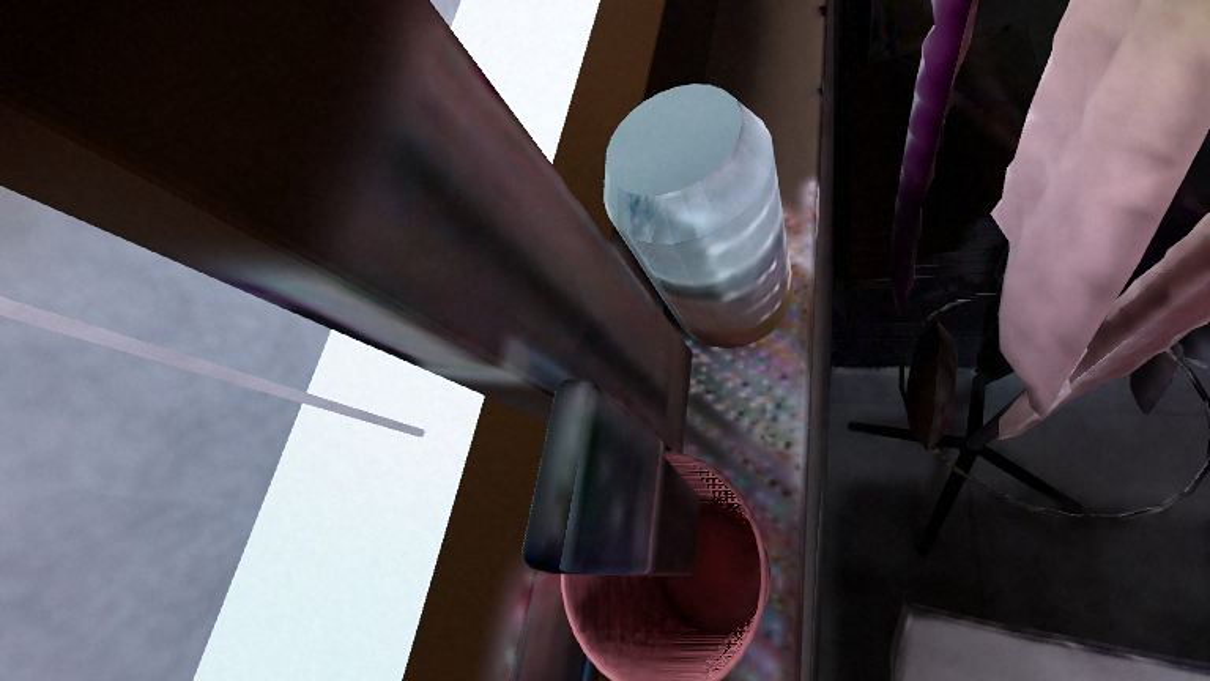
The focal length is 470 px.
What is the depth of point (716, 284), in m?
0.23
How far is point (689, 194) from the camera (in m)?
0.19
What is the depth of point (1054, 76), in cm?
17.8
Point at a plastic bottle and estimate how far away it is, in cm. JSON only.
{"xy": [709, 243], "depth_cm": 20.3}
